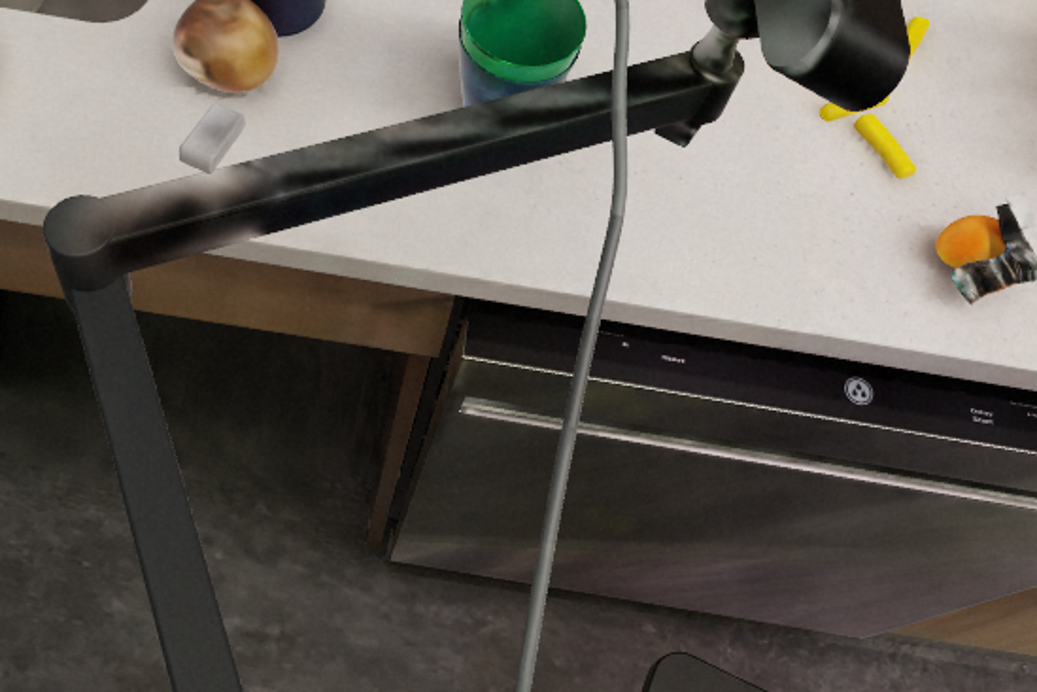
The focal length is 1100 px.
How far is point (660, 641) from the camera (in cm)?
144.8
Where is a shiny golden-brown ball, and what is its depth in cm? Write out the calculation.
Pixel: (229, 55)
Endpoints: (189, 5), (266, 83)
Apparent size = √((266 - 189)² + (83 - 5)²) = 110 px
True size ≈ 7.0 cm
Distance from the camera = focal length × true size / apparent size = 1100 × 7.0 / 110 = 70.0 cm
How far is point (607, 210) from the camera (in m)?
0.74
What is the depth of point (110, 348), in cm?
38.8
